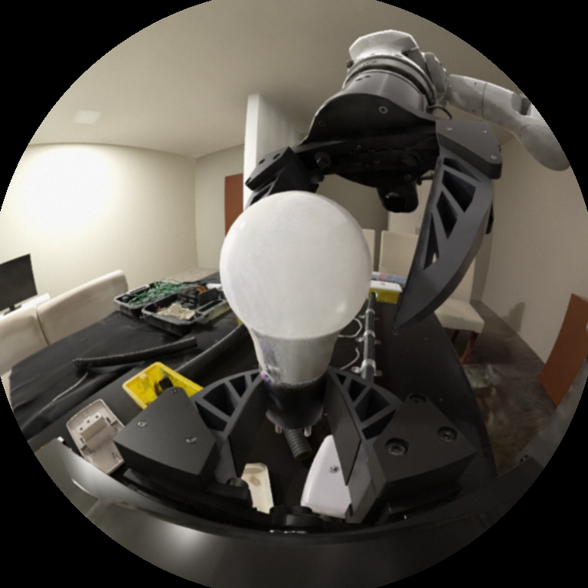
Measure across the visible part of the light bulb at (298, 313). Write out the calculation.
Physical span ≈ 4.3 cm
Opposite edges: (222, 284), (342, 330)
Apparent span = √((342 − 222)² + (330 − 284)²) = 129 px
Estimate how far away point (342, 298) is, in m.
0.059
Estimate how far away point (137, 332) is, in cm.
43.6
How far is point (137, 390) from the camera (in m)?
0.212
